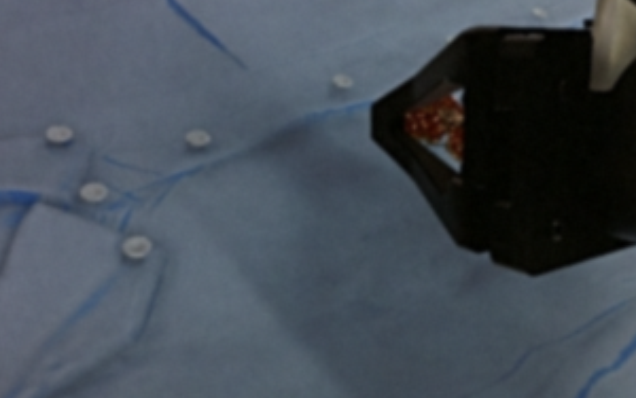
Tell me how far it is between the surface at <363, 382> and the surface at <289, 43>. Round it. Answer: 10in
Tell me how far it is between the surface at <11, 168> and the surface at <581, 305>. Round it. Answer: 10in
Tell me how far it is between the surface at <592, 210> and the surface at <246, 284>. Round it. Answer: 6in
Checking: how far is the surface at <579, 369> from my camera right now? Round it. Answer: 11in
